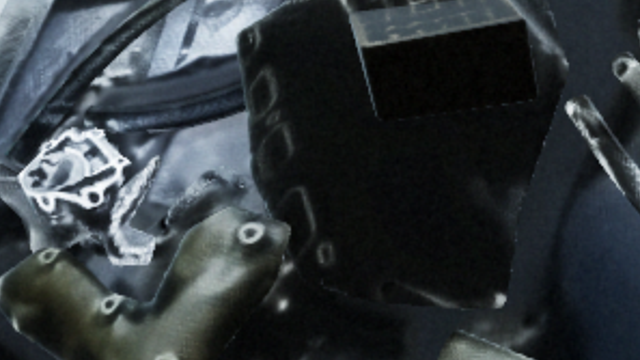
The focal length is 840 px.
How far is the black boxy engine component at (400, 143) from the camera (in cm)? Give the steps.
Real size ~ 21.4 cm
Edge pixels: (256, 188), (562, 94)
Size in pixels = sqrt((562 - 256)**2 + (188 - 94)**2) = 320 px
Depth = focal length * real size / size in pixels = 840 * 21.4 / 320 = 56.2 cm
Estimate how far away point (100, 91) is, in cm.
80.8
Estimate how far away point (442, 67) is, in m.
0.545
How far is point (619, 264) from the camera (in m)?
0.512
